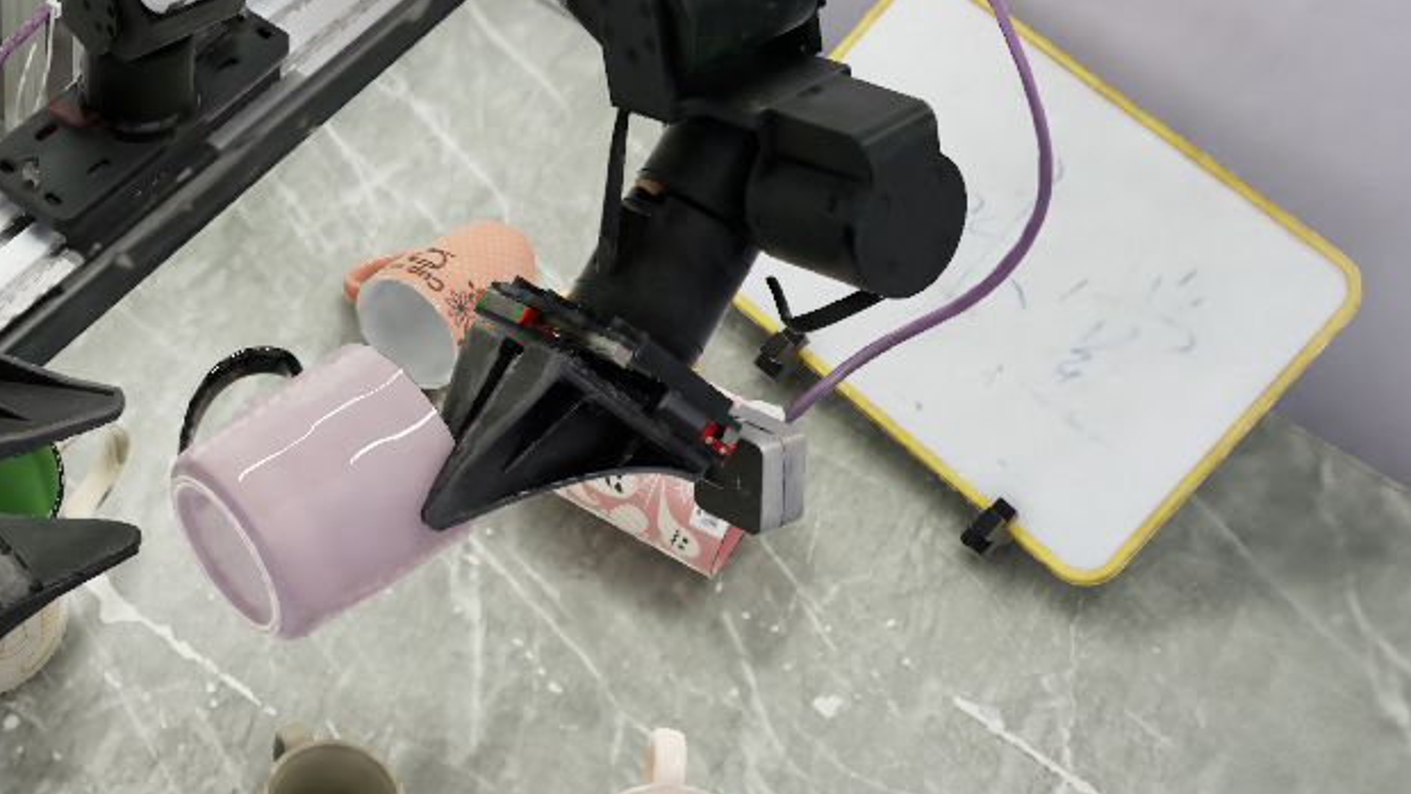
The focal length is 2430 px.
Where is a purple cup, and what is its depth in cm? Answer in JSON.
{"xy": [317, 517], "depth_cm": 88.8}
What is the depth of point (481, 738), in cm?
117.3
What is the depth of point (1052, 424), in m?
1.256
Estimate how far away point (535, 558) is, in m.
1.242
